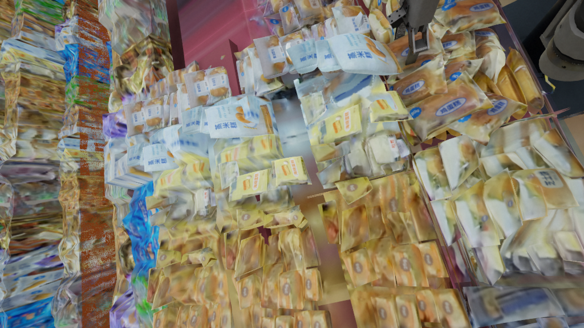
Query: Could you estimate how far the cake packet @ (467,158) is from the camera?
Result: 0.449 metres
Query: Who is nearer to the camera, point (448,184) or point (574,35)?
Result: point (574,35)
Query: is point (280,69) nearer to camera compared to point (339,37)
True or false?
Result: false
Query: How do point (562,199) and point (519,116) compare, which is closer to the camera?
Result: point (562,199)
